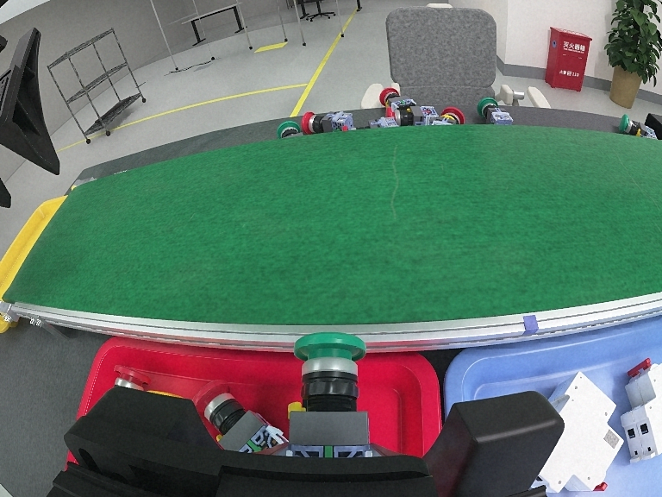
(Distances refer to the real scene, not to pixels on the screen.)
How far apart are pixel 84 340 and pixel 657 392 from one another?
59.9 cm

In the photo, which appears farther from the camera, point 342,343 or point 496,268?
point 496,268

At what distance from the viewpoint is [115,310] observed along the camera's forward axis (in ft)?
0.820

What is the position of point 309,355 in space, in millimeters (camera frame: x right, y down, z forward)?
(-11, 56, 160)

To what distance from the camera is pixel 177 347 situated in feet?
0.840

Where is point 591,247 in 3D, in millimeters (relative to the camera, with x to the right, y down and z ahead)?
(223, -1, 208)

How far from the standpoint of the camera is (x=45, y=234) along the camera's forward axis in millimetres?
379

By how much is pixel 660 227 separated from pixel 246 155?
487mm

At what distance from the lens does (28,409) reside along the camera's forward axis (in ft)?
0.813

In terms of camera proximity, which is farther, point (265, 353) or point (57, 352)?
point (57, 352)

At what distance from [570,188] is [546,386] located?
0.193 meters

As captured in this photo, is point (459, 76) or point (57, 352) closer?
point (57, 352)

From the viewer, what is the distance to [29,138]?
14.7 centimetres

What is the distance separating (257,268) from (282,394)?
0.107 meters

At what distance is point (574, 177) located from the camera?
264mm

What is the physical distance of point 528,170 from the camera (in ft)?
0.918

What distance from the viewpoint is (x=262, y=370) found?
24.2 cm
